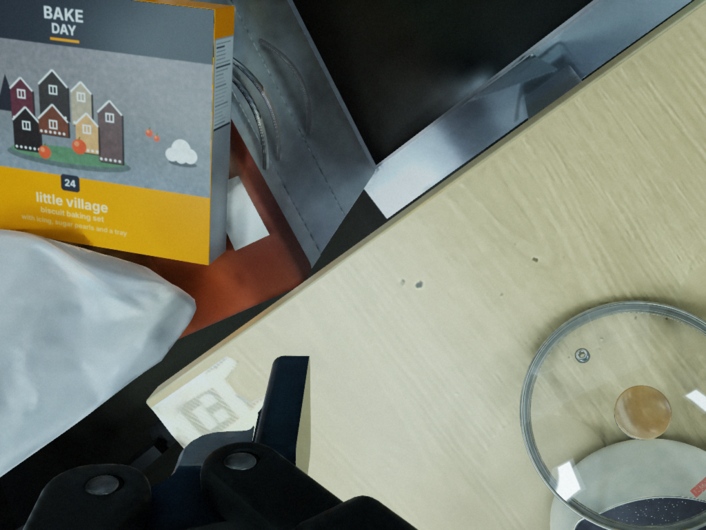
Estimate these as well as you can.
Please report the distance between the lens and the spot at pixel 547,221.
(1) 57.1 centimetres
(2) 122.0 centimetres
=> 1
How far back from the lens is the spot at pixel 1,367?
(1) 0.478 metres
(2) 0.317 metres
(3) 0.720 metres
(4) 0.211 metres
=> 3
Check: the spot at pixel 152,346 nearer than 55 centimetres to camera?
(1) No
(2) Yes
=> 1
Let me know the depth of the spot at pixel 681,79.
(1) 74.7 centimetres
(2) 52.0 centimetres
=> 2
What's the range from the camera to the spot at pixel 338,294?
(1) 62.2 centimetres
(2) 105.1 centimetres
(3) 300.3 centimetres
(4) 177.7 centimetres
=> 1
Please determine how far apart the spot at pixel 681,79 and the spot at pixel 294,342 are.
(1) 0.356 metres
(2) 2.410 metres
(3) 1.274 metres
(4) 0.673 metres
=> 1
